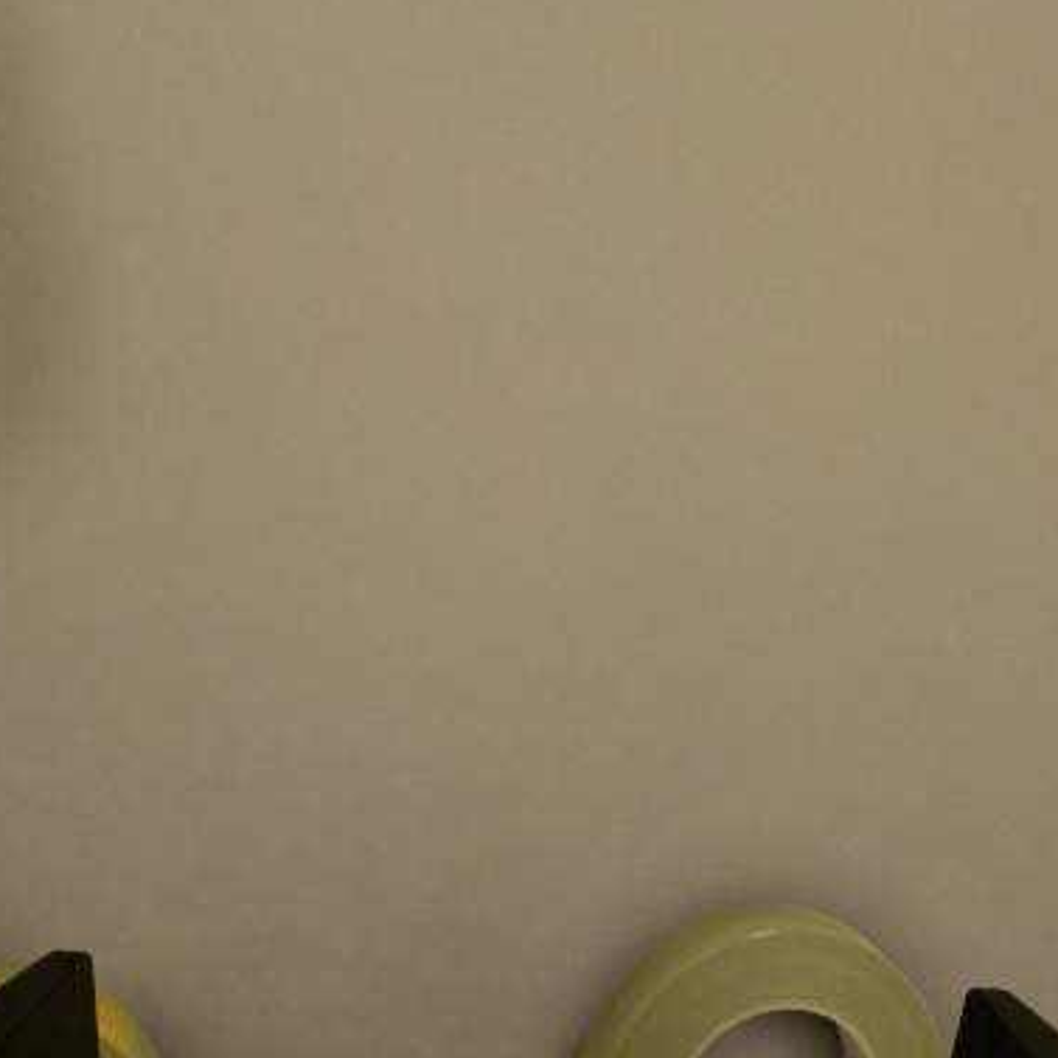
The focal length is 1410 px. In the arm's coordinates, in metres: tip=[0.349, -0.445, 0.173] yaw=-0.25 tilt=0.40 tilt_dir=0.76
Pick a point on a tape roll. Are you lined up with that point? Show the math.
Tape roll: at (761, 944)
Spot straight below the gripper: (404, 751)
Offset right in the picture ≈ 0.049 m
Offset up in the picture ≈ -0.024 m
Picture right, in the arm's axes = (cos(yaw), sin(yaw)) = (cos(-0.25), sin(-0.25)) = (0.969, -0.247)
Picture up, in the arm's axes = (-sin(yaw), cos(yaw)) = (0.247, 0.969)
Move = offset right × picture right + offset up × picture up = 0.049 × (0.969, -0.247) + (-0.024) × (0.247, 0.969) = (0.042, -0.035) m
Target = tip + move = (0.349, -0.445) + (0.042, -0.035) = (0.391, -0.480) m
Length of the move = √(0.042² + (-0.035)²) = 0.055 m
Lined up (within 0.02 m)? 0.055 ≥ 0.02, so no
